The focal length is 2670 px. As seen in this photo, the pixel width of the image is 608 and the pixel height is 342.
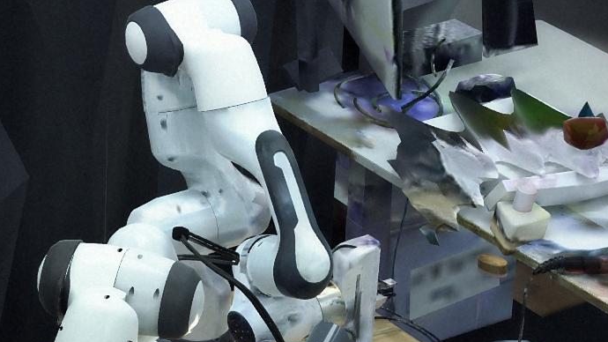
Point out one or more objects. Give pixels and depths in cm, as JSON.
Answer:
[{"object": "off-white container", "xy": [522, 226], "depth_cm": 481.9}, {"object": "crumpled wrapping", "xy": [450, 162], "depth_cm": 499.1}]

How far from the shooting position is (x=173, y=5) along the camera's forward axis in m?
4.15

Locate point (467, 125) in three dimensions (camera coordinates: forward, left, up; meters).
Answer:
(5.091, -0.311, 0.086)

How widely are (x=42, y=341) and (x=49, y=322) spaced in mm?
45

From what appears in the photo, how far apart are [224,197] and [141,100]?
4.004 ft

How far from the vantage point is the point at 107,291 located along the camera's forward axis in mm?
3419

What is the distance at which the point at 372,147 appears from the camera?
519.9 centimetres

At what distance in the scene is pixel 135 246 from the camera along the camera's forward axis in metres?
3.54

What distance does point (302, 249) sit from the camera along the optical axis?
405.7 centimetres

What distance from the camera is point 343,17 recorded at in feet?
17.53

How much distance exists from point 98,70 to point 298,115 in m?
0.41

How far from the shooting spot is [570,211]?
16.333 feet

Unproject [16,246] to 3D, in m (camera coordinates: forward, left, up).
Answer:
(5.410, 0.584, -0.153)

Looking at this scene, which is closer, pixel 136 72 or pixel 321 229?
pixel 136 72

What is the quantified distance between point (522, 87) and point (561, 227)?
639 millimetres

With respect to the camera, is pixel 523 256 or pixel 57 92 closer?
pixel 523 256

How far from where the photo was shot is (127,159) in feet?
18.06
